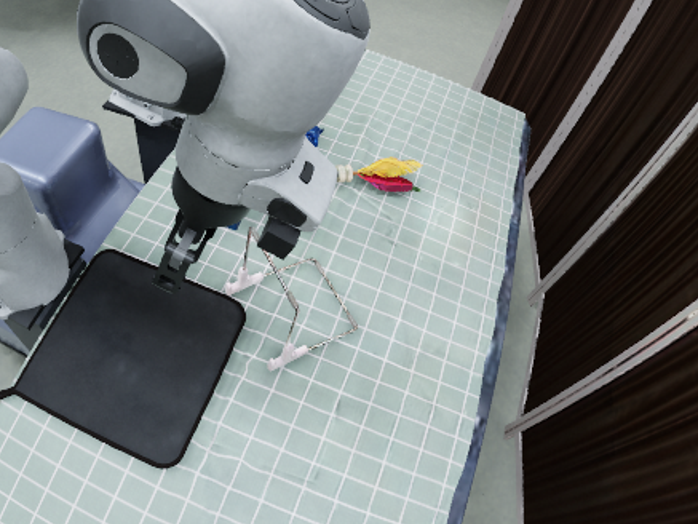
In the depth comparison of the wire stand at [273, 363] and the spot at pixel [331, 117], the closer one is the wire stand at [273, 363].
Comparing how far the black mat at [130, 342] and the spot at pixel [494, 182] are from the camera, the farther is the spot at pixel [494, 182].
The estimated distance from the wire stand at [273, 363] to the black mat at [130, 342] is 221 millimeters.
The depth gap between the spot at pixel [396, 123] and the farther spot at pixel [118, 162] is 716 millimeters.
Measured point to point, the spot at pixel [396, 123] and the spot at pixel [224, 297] are 588 millimeters apart.
